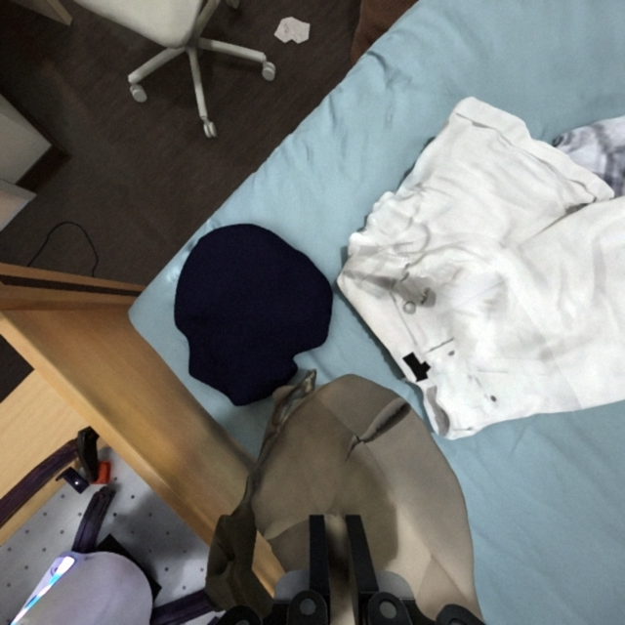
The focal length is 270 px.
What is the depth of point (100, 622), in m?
0.329
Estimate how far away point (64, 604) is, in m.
0.330
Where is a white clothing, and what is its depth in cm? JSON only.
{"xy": [466, 297], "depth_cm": 35.6}
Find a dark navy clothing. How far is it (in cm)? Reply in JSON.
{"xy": [252, 301], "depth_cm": 38.3}
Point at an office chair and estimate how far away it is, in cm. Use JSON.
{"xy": [168, 25], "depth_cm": 85.2}
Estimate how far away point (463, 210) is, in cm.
36.9
